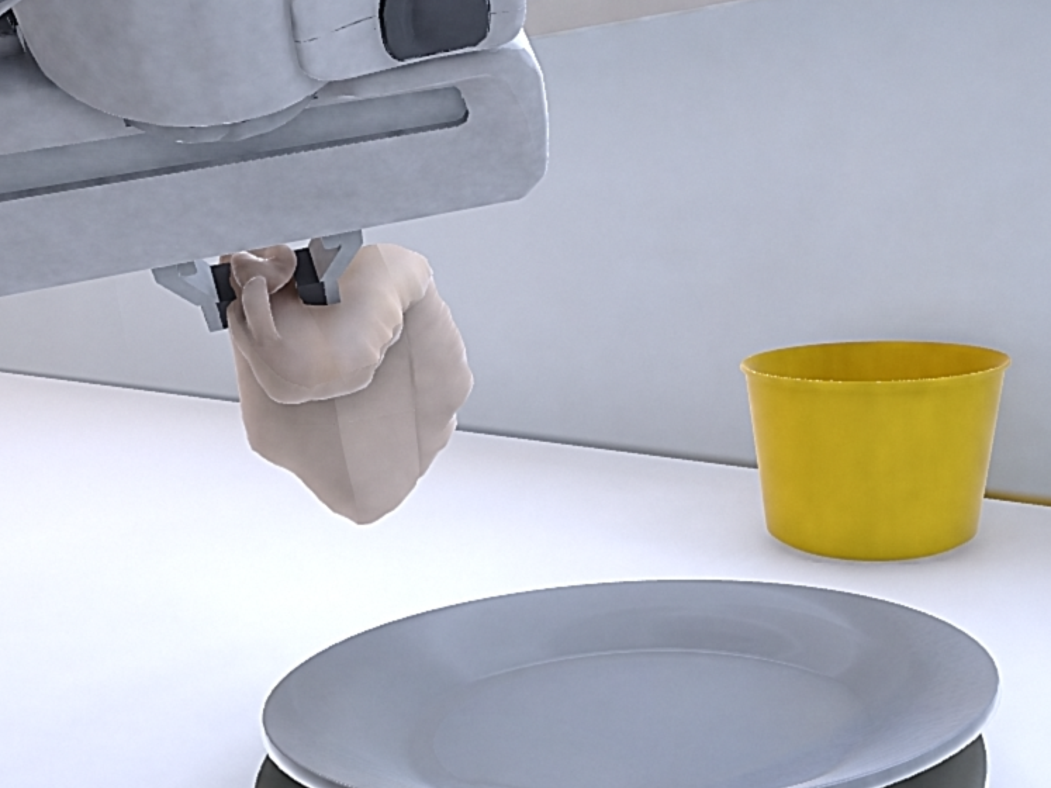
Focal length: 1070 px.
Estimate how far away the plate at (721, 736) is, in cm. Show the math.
Real span: about 20.8 cm
Edges: (263, 709), (1000, 704)
Span in pixels = sqrt((1000 - 263)^2 + (709 - 704)^2) = 737 px
Depth = focal length * real span / span in pixels = 1070 * 20.8 / 737 = 30.2 cm
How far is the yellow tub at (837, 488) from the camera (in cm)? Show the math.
Real span: about 12.1 cm
Edges: (755, 450), (991, 450)
Span in pixels = 991 - 755 = 236 px
Depth = focal length * real span / span in pixels = 1070 * 12.1 / 236 = 54.9 cm
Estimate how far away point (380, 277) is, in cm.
40.9
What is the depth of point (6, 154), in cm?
29.1
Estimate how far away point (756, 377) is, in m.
0.550
